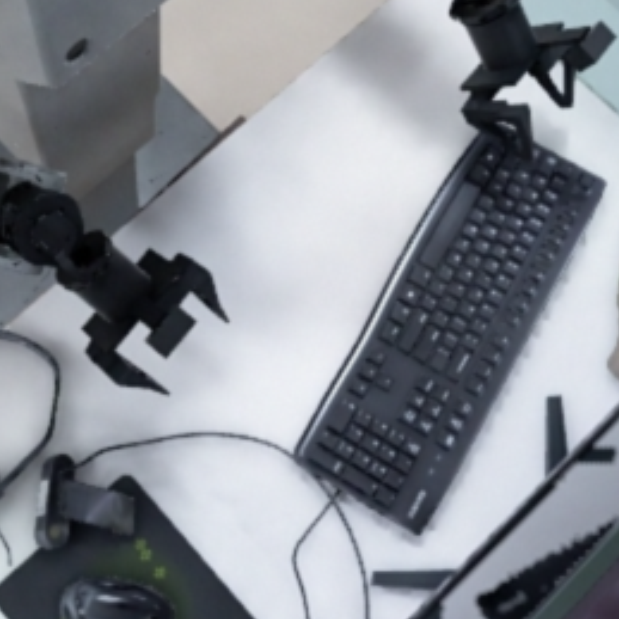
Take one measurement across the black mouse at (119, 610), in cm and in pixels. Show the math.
True size ≈ 11.0 cm
Endpoints: (60, 610), (174, 610)
Size in the image = 174 - 60 = 114 px
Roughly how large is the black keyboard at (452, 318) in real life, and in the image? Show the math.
True size ≈ 44.6 cm
Endpoints: (354, 499), (546, 148)
Size in the image = √((546 - 354)² + (499 - 148)²) = 400 px
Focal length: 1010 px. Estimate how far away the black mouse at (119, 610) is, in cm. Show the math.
Depth = focal length · true size / size in the image = 1010 · 11.0 / 114 = 97.5 cm
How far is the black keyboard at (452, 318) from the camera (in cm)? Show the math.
Depth = focal length · true size / size in the image = 1010 · 44.6 / 400 = 112.6 cm
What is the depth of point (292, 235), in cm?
111.9
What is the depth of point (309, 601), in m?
1.01
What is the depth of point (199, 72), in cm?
200.3
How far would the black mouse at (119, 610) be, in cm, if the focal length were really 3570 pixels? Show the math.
Depth = focal length · true size / size in the image = 3570 · 11.0 / 114 = 344.5 cm
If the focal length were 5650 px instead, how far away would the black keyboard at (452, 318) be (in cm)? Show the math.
Depth = focal length · true size / size in the image = 5650 · 44.6 / 400 = 630.0 cm
